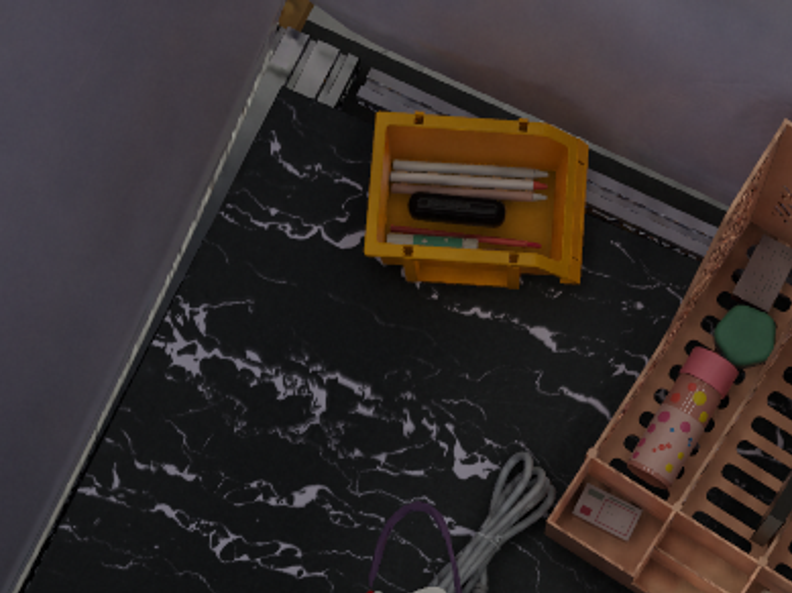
The real-world width of the yellow bin at 528,139 is close to 18cm.
The segment joining the bundled white cord at 520,486 and the yellow bin at 528,139 has a length of 29cm.
